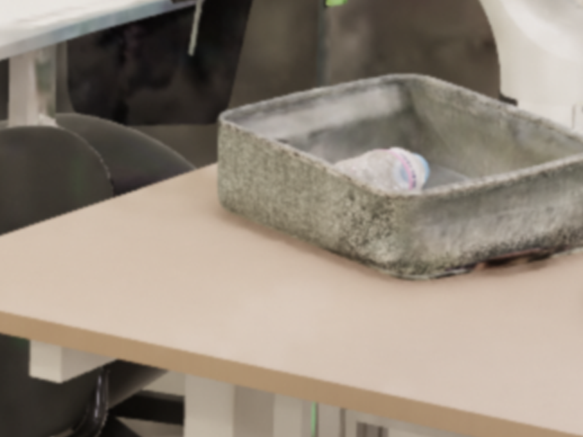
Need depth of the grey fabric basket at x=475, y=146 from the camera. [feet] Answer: 8.2 ft
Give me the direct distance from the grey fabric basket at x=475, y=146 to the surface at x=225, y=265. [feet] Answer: 1.0 ft
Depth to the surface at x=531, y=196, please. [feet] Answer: 7.6 ft
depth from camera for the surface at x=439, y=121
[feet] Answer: 8.4 ft
